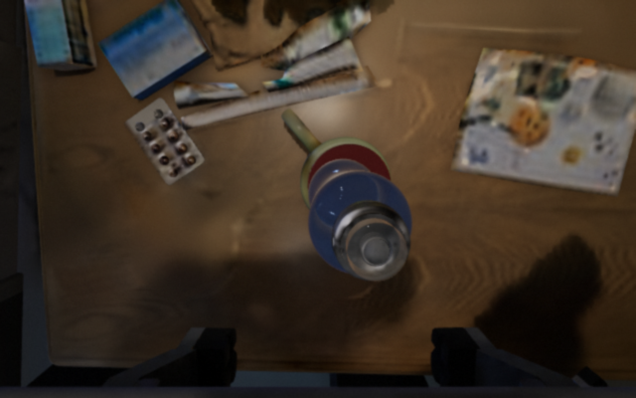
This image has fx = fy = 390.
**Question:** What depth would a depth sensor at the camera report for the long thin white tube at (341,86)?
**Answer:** 48.6 cm

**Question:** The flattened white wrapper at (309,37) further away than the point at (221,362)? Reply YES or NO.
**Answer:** YES

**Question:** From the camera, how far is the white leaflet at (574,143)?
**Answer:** 49.9 cm

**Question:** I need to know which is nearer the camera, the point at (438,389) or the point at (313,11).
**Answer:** the point at (438,389)

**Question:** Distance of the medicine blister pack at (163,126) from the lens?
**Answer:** 49.1 cm

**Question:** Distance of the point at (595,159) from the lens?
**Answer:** 50.2 cm

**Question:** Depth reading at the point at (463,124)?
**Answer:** 49.6 cm

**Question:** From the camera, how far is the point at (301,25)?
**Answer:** 47.1 cm

